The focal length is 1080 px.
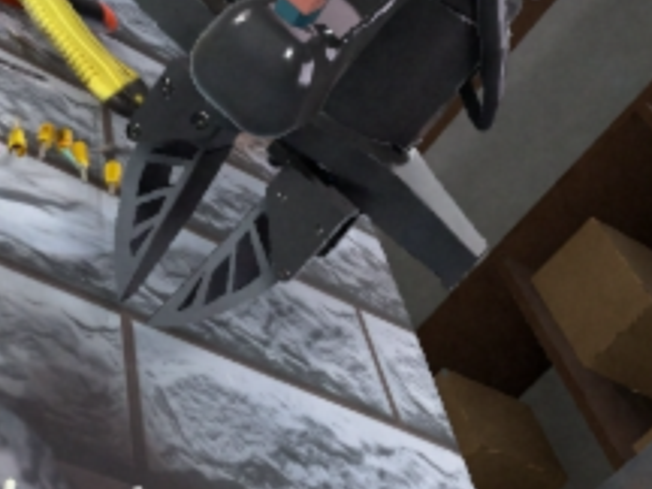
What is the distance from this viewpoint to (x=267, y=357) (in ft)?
1.61

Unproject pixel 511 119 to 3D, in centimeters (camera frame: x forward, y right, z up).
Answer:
(222.2, 36.4, 25.0)

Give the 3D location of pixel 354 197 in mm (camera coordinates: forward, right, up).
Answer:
(337, 8, 14)

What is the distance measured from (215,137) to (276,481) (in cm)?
14.9

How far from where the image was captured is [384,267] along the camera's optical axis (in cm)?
65.7

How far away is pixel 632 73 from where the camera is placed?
7.305 feet

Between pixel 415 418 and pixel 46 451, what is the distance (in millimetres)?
229

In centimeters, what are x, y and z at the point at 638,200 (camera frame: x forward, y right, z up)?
(202.4, 55.4, 7.8)

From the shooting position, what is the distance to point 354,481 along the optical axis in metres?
0.46

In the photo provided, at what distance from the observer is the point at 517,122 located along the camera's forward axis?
223.1cm

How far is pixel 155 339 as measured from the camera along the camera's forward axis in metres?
0.44

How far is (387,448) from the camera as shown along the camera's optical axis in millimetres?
498

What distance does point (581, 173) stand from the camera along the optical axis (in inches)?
76.82

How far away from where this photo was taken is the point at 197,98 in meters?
0.34
